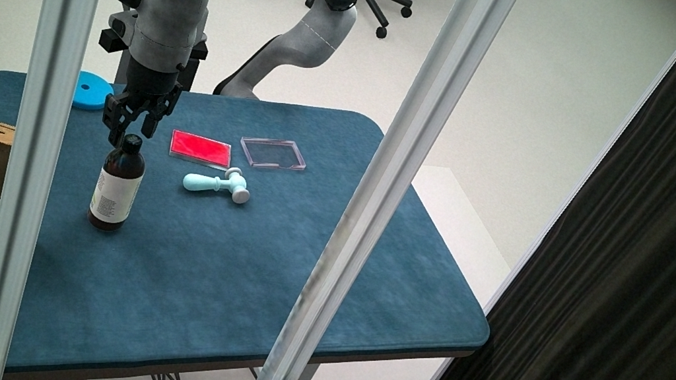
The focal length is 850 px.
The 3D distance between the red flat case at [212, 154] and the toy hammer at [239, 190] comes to 0.13 m.
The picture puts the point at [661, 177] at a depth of 1.30 m.
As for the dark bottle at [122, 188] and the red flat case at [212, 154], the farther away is the red flat case.
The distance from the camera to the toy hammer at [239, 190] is 1.62 m.
